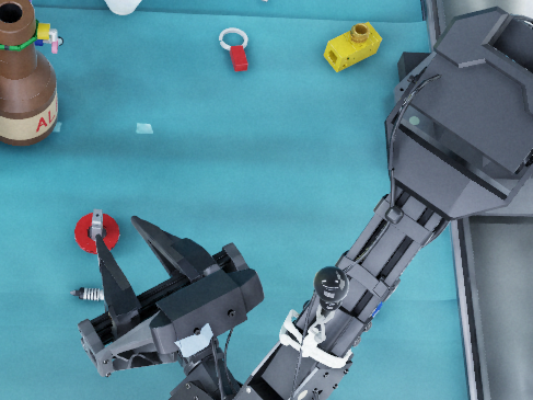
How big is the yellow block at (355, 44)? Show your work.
True size ≈ 6.1 cm
Edges: (328, 61), (376, 31)
Size in the image = sqrt((376 - 328)^2 + (61 - 31)^2) = 57 px
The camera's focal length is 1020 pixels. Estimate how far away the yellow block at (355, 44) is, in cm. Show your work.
Depth = focal length * true size / size in the image = 1020 * 6.1 / 57 = 109.2 cm
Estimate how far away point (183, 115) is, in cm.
107.8
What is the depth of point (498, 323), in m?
1.014
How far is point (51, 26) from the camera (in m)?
1.111
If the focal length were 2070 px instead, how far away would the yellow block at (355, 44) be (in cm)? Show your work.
Depth = focal length * true size / size in the image = 2070 * 6.1 / 57 = 221.5 cm
